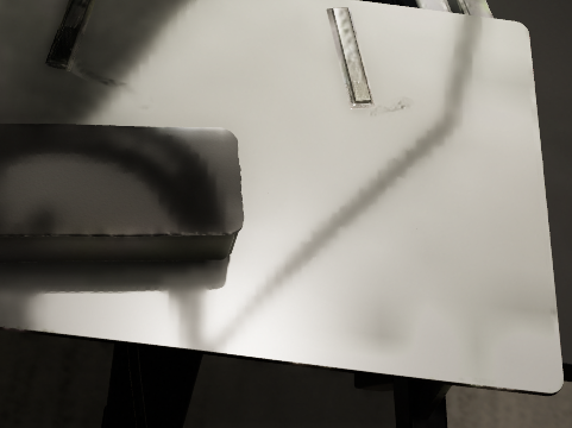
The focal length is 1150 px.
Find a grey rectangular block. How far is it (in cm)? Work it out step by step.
Position in the image: (118, 212)
Endpoints: (84, 125), (84, 261)
Size in pixels = 261 - 125 = 136 px
True size ≈ 5.7 cm
Distance from the camera = focal length * true size / size in pixels = 1150 * 5.7 / 136 = 48.2 cm
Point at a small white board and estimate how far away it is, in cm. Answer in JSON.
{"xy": [356, 255], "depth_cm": 49.9}
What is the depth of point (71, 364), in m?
1.480
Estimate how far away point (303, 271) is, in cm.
49.2
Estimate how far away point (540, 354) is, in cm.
48.2
